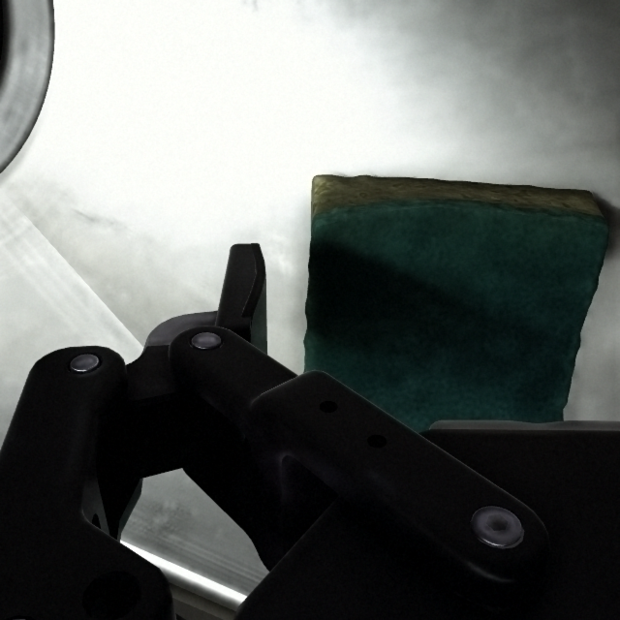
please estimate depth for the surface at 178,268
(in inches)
7.7 in
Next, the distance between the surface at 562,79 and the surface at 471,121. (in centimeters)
2.3 cm
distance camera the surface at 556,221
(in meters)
0.164 m
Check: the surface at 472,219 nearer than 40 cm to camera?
yes
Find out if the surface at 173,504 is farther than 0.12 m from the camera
yes
